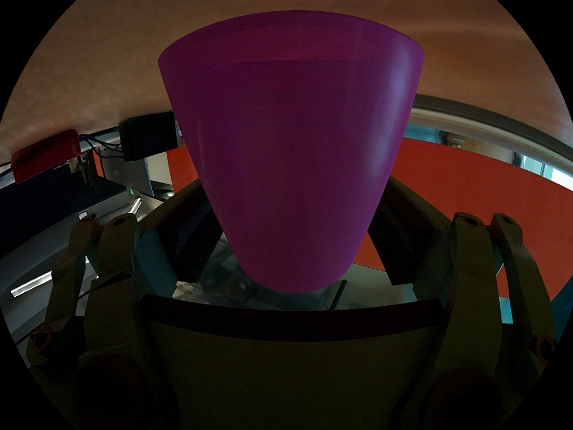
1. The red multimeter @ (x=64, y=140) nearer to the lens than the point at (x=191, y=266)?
no
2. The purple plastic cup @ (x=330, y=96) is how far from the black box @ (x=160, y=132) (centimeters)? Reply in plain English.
The black box @ (x=160, y=132) and the purple plastic cup @ (x=330, y=96) sit about 54.6 cm from each other.
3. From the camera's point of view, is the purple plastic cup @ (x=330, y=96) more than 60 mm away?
no
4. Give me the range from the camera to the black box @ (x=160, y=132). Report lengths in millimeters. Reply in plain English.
The distance between the lens and the black box @ (x=160, y=132) is 426 mm.
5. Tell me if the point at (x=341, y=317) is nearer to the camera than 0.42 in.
no
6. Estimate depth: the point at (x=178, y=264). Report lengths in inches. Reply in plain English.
Looking through the camera, the point at (x=178, y=264) is about 2.2 in away.
